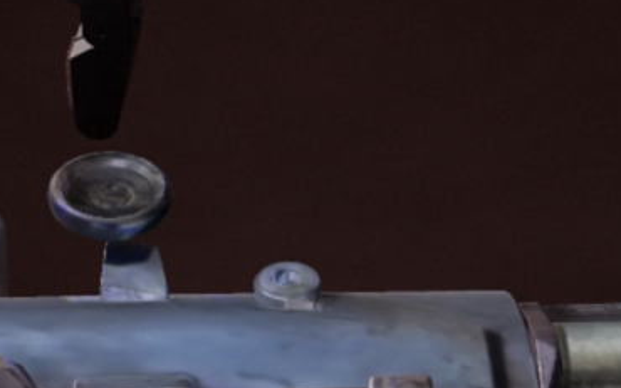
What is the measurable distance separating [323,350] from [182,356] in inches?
2.14

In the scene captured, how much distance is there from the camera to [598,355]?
4.102 ft

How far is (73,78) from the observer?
4.979ft

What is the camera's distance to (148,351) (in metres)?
1.246

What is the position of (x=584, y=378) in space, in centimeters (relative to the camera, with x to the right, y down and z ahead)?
(10.5, 7.1, 124.9)

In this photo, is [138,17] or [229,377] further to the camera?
[138,17]

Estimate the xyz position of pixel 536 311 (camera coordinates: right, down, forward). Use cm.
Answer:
(9.0, 4.7, 129.1)

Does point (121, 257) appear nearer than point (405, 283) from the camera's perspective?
Yes

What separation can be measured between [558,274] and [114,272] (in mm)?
1717

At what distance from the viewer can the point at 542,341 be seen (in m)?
1.253

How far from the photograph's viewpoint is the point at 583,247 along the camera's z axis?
3020mm

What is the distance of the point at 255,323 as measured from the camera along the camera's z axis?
4.153 feet

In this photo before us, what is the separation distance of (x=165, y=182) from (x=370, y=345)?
0.120 metres

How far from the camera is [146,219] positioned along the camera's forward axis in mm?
1294

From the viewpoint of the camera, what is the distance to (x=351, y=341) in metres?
1.255

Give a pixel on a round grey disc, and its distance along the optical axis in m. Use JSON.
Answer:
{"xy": [91, 188], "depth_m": 1.316}

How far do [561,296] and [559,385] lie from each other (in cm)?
171.9

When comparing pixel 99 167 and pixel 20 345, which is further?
pixel 99 167
